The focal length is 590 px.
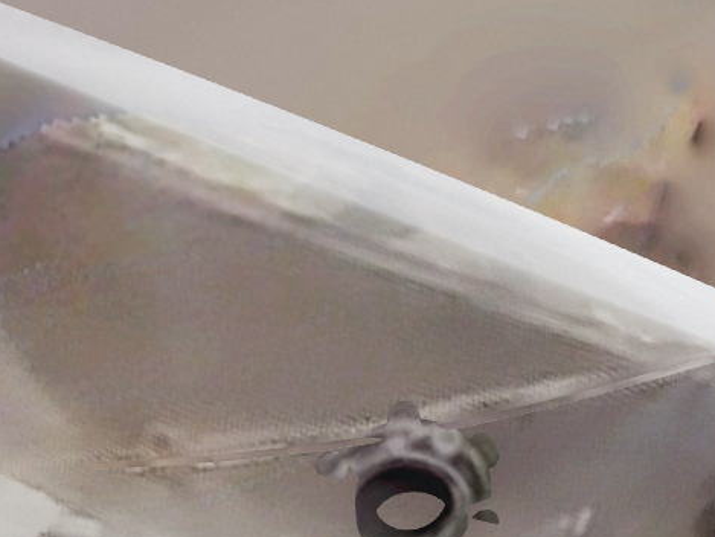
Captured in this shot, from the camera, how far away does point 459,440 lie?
9.51 inches

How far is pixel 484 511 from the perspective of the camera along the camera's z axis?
24.8 cm

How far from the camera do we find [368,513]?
0.23 metres

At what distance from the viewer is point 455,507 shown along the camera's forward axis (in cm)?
22.8

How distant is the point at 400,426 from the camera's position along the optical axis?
0.779 feet

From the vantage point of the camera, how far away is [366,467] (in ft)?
0.80

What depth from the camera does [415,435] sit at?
0.782ft

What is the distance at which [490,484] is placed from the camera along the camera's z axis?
9.74 inches
